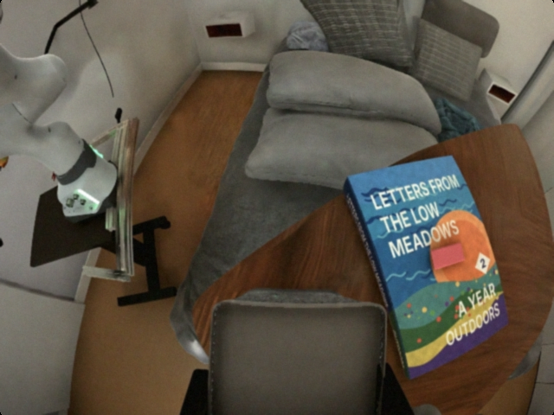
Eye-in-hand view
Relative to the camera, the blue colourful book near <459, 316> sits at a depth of 18.7 centimetres.
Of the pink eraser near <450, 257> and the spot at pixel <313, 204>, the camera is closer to the pink eraser near <450, 257>.
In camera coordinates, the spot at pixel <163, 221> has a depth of 120.5 centimetres.
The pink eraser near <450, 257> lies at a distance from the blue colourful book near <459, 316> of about 6.9 centimetres.
